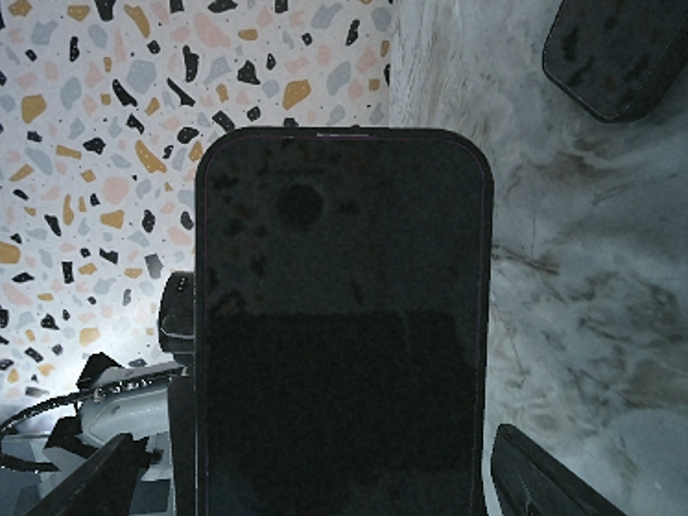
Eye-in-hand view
Operator: Depth estimate for point 198,492, please.
Robot: 9.6 cm
Operator: Tell me if the phone near 360,380 is farther away than point 581,433. (yes/no)
Robot: No
Operator: What's the z-distance of point 508,216 from the camera?
Robot: 27.1 cm
Operator: Farther one, point 583,124 or point 297,301?
Robot: Point 583,124
Operator: How far is point 237,382 from where the picture was taken?
Robot: 9.3 cm
